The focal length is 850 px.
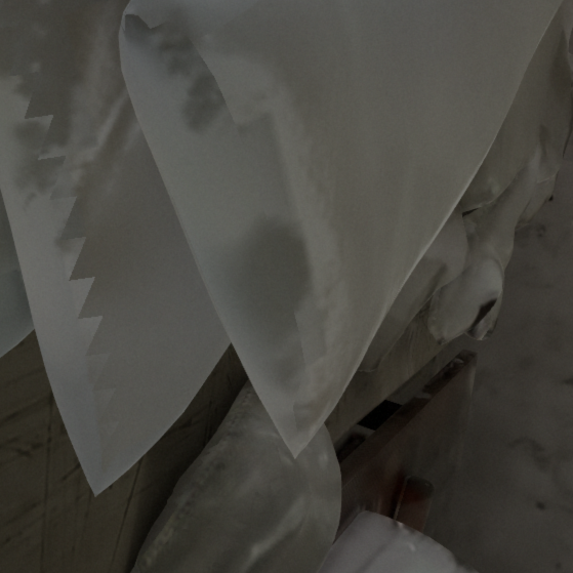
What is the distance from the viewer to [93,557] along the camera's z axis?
59.2 centimetres

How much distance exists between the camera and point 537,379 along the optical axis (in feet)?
6.43

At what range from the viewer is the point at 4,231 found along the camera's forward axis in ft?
0.70

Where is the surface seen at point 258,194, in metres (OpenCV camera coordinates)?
(-0.005, -0.018, 0.159)

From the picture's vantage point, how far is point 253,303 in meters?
0.18

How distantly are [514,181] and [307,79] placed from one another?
1103 mm

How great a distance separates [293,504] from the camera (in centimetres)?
62.3

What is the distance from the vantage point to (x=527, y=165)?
3.964ft

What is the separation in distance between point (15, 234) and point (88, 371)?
4.1 cm

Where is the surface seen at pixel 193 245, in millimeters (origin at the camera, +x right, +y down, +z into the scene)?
(-20, -9, 181)

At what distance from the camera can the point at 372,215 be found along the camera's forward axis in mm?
190

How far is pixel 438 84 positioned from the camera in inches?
8.89

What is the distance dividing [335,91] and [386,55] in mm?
34

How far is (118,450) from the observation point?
23.6 centimetres

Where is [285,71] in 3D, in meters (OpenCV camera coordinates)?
(0.000, -0.038, 0.147)
